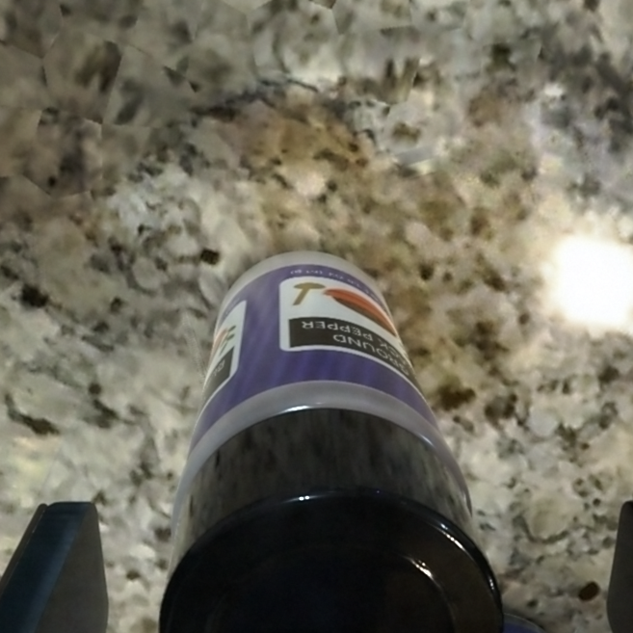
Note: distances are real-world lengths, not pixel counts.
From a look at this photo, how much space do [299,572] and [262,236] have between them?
111 millimetres

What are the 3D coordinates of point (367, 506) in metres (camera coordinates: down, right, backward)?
(0.022, 0.006, -0.085)

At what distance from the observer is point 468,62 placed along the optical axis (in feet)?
0.569

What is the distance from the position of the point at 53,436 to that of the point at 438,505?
14.5 cm

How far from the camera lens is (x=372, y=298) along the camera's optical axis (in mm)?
168

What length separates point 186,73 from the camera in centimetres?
17.1

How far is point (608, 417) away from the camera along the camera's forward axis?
0.209 m

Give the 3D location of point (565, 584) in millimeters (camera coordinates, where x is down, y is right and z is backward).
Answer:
(83, 77, -228)

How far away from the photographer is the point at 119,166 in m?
0.177

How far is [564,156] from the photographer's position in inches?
7.19

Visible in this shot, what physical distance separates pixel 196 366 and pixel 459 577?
12.1cm

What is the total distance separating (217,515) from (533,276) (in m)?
0.131

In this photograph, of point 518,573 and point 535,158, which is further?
point 518,573

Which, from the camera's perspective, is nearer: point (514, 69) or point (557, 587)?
point (514, 69)

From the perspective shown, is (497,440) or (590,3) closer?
(590,3)

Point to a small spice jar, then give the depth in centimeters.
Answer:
[329, 305], 14.5 centimeters

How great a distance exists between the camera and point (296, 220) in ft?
0.606

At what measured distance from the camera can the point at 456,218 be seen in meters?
0.187
